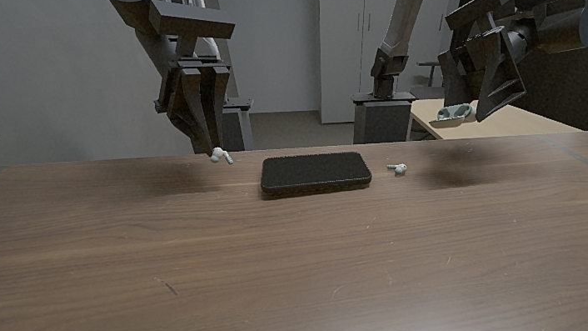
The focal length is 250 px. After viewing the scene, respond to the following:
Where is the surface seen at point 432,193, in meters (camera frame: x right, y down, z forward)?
(0.218, 0.041, 0.353)

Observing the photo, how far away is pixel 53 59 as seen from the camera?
904 millimetres

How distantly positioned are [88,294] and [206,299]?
0.116 m

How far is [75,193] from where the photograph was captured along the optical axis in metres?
0.445

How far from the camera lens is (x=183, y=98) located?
1.221 feet

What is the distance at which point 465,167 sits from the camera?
0.398m

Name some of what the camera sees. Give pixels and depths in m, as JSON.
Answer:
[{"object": "white earbud case", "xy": [450, 117], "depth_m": 0.339}, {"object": "black phone", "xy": [283, 170], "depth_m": 0.408}]

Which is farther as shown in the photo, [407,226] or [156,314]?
[407,226]

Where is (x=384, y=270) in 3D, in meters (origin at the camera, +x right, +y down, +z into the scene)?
(0.102, 0.111, 0.263)

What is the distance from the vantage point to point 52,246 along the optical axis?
0.356 meters

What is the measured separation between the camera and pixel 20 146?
2.656 feet

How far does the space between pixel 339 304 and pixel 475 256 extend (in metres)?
0.164

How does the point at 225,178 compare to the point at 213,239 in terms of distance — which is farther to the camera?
the point at 225,178

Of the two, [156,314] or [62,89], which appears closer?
[156,314]

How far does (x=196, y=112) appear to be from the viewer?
36.4cm

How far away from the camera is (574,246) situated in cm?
24.8

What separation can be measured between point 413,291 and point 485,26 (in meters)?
0.400

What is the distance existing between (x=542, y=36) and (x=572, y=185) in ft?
0.783
